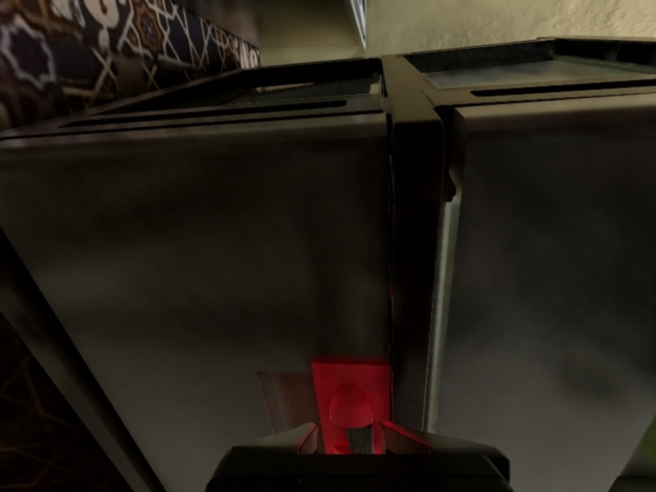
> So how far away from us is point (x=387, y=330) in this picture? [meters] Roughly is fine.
Approximately 0.14 meters
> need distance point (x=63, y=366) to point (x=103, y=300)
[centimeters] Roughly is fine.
Approximately 5 centimeters
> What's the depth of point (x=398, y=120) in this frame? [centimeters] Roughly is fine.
Approximately 11 centimeters
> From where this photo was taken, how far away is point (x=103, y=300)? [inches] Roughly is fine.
Approximately 6 inches
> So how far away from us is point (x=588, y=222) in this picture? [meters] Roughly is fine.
Approximately 0.11 meters
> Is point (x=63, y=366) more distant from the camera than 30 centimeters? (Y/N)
N
